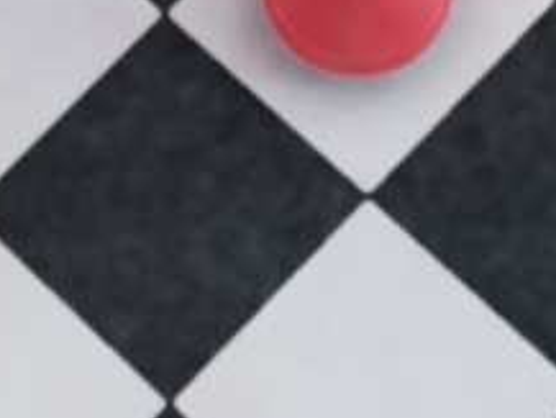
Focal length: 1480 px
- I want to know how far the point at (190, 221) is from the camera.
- approx. 11.2 cm
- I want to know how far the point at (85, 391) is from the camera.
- approx. 10.9 cm
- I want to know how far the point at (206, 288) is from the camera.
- approx. 11.1 cm
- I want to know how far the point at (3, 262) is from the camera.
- approx. 11.2 cm
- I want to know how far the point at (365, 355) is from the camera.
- approx. 10.9 cm
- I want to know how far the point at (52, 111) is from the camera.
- approx. 11.5 cm
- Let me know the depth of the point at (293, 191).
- approx. 11.3 cm
